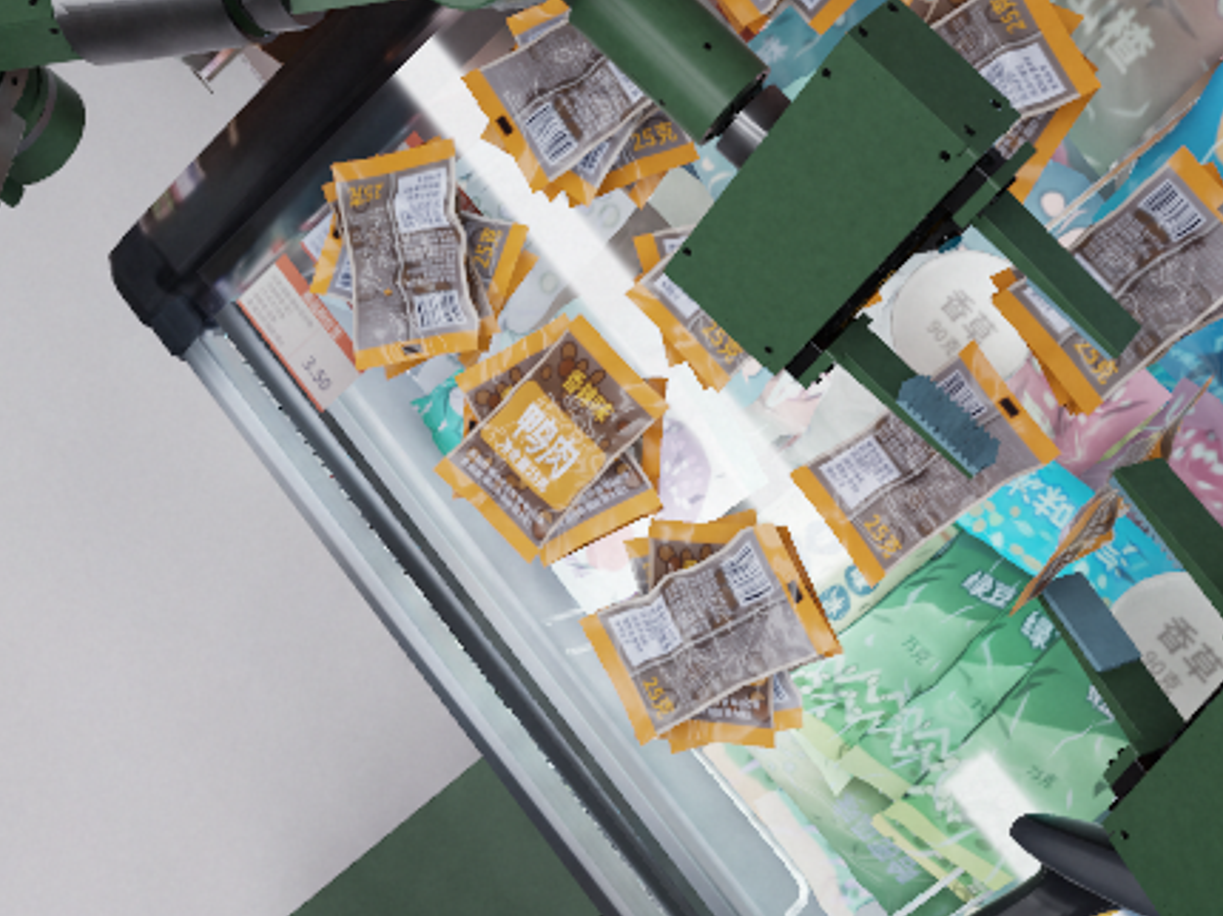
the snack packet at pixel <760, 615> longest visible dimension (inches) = 4.5
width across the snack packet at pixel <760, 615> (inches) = 2.7
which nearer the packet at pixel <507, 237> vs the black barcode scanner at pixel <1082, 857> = black barcode scanner
